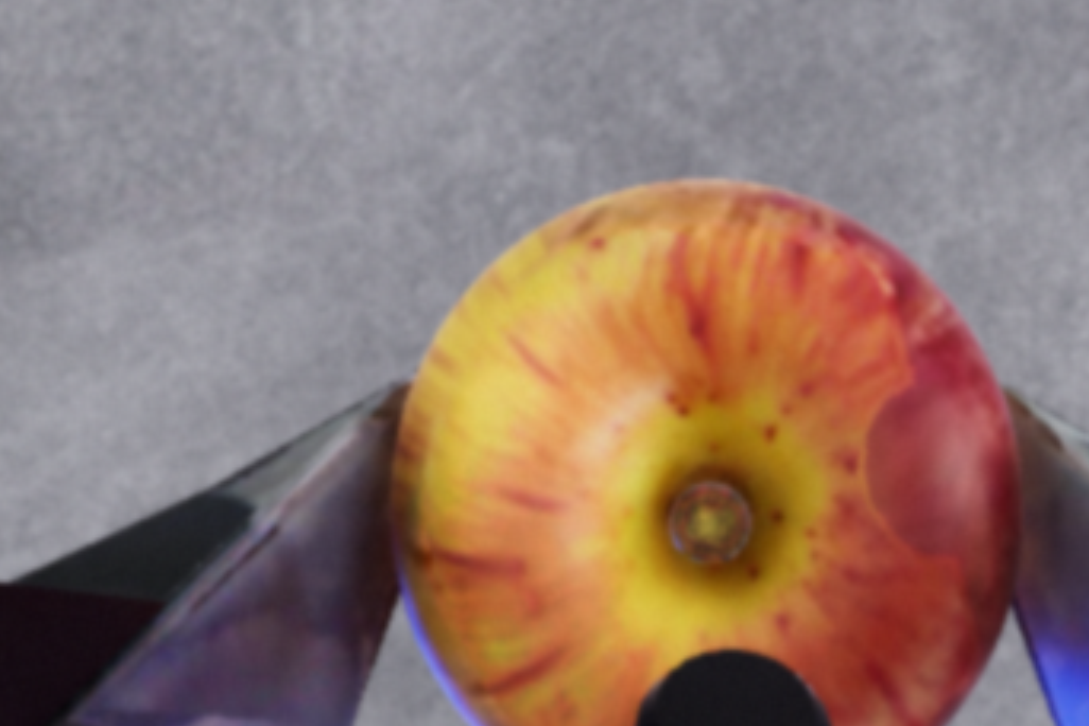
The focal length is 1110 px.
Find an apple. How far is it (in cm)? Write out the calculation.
Pixel: (762, 421)
Opposite edges: (392, 520), (1021, 479)
Span in pixels = √((1021 − 392)² + (520 − 479)²) = 630 px
Actual span ≈ 6.4 cm
Depth = focal length × actual span / span in pixels = 1110 × 6.4 / 630 = 11.3 cm
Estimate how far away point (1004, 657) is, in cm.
23.7
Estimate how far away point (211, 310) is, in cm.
23.8
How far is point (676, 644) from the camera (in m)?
0.107
